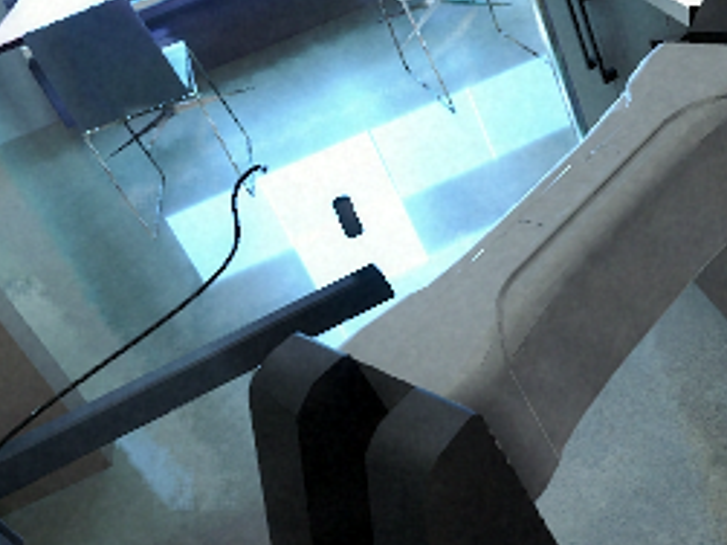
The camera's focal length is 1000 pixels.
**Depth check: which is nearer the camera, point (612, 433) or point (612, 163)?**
Point (612, 163).

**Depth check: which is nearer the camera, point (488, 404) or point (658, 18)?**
Point (488, 404).

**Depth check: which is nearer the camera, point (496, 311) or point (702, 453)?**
Point (496, 311).

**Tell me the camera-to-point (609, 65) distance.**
Approx. 6.9 ft.

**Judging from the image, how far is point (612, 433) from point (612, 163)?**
Approx. 5.8 ft.

